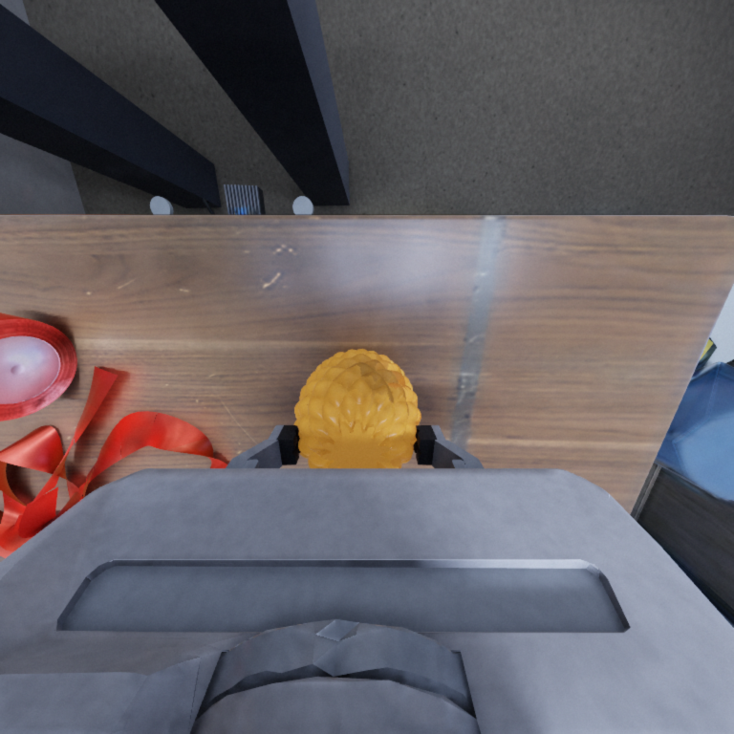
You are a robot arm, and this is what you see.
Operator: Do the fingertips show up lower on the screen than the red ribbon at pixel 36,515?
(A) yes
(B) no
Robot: B
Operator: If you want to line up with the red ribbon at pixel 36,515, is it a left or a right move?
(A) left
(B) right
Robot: A
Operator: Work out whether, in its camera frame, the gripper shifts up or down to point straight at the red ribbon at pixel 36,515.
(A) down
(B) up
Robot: A
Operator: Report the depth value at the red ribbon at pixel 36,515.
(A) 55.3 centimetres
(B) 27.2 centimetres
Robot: B
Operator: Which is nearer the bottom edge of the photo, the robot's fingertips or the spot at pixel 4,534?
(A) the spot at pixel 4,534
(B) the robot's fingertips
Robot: A
